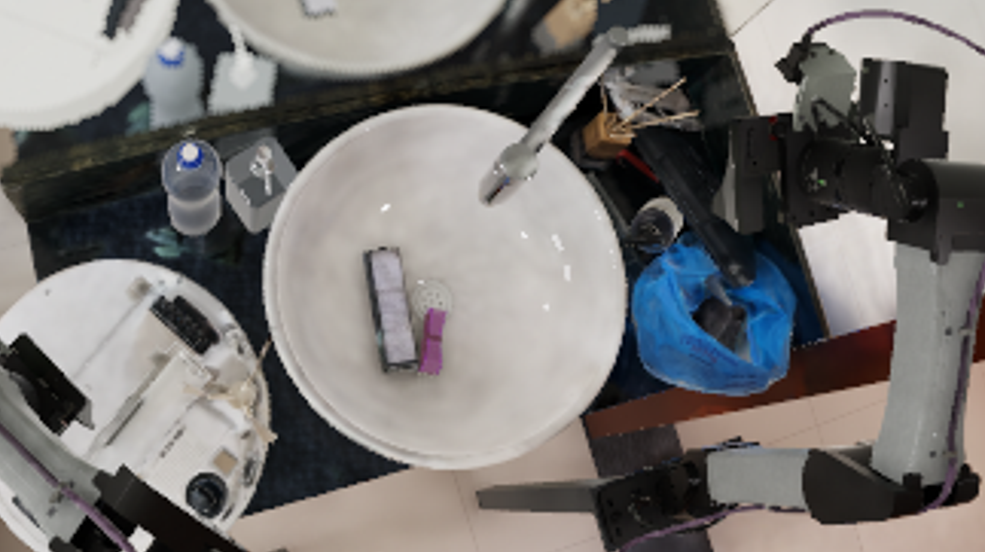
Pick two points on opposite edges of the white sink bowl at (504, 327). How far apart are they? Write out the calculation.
Physical span: about 41.9 cm
Edges: (314, 155), (576, 417)
Span in the image = sqrt((576 - 314)^2 + (417 - 155)^2) = 371 px
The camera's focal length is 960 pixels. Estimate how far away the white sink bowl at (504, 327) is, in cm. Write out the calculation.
Distance = focal length * physical span / span in the image = 960 * 41.9 / 371 = 108.4 cm
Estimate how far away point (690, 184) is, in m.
1.288
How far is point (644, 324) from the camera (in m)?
1.162
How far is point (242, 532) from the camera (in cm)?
178.9
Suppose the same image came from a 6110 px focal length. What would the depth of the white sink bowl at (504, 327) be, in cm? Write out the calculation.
Distance = focal length * physical span / span in the image = 6110 * 41.9 / 371 = 690.1 cm
